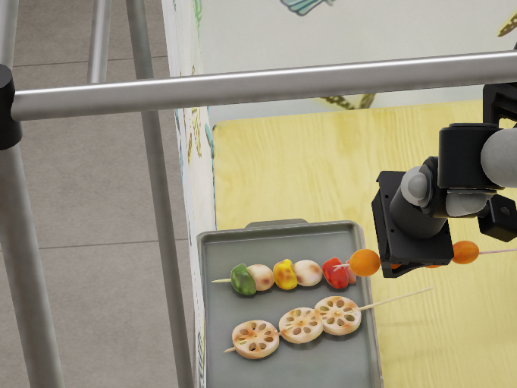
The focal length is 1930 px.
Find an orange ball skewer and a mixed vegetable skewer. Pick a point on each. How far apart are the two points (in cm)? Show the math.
Orange ball skewer: pixel (369, 261), depth: about 199.1 cm
Mixed vegetable skewer: pixel (249, 285), depth: about 217.9 cm
Gap in the image plane: about 13.0 cm
Depth gap = 217.9 - 199.1 = 18.8 cm
Distance = sqrt(gap in the image plane^2 + depth gap^2) = sqrt(13.0^2 + 18.8^2) = 22.9 cm
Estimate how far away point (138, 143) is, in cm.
377.4
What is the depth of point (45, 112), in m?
1.177
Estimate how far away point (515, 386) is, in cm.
214.7
